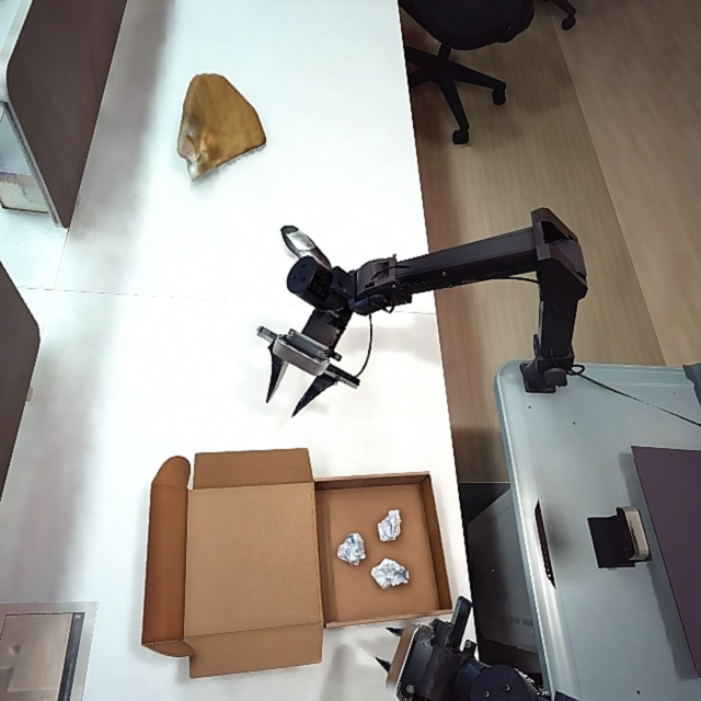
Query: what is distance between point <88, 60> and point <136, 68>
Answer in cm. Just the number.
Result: 21.2
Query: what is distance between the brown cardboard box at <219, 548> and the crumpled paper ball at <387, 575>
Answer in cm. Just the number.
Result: 25.4
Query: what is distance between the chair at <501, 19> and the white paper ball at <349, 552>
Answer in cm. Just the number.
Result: 208.3
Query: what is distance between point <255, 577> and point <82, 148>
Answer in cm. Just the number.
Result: 85.8
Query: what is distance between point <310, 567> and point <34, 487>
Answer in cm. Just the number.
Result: 42.8
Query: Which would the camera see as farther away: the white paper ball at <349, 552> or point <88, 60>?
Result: point <88, 60>
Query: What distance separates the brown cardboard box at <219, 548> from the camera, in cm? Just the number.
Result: 76.5
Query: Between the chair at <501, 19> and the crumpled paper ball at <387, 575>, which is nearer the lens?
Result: crumpled paper ball
